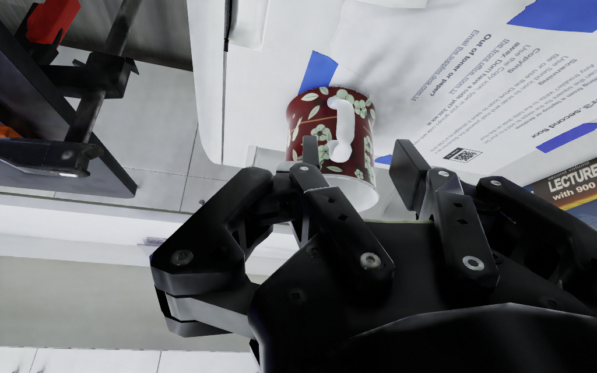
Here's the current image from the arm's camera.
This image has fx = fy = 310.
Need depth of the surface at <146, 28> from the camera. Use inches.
55.5 in.

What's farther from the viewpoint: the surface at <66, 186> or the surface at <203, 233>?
The surface at <66, 186>.

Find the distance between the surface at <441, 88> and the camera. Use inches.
10.9 in.

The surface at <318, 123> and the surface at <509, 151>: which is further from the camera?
The surface at <509, 151>.

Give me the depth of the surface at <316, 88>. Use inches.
11.0 in.

